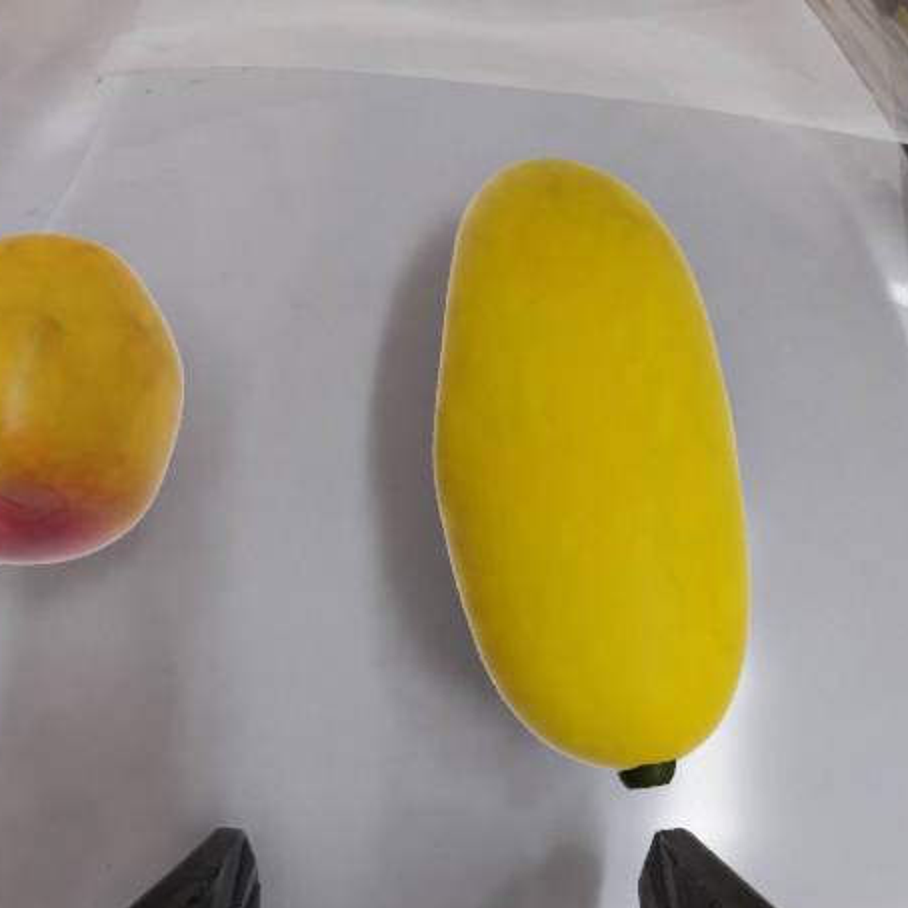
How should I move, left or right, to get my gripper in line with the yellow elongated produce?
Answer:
right
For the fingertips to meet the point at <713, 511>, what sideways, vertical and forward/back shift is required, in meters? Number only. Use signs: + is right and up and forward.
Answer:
[0.036, 0.056, 0.017]
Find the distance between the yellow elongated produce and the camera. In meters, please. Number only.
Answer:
0.083
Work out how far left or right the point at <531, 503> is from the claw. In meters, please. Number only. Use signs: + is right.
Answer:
0.009
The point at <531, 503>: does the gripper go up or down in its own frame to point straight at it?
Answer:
up
